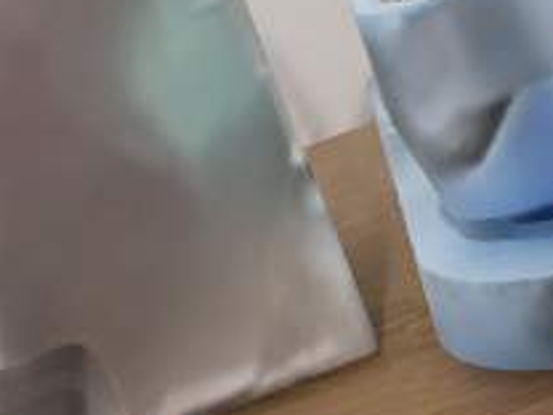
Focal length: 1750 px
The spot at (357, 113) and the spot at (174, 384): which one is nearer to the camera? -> the spot at (174, 384)
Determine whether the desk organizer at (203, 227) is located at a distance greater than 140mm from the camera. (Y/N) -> Y
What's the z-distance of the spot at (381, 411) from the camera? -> 311mm
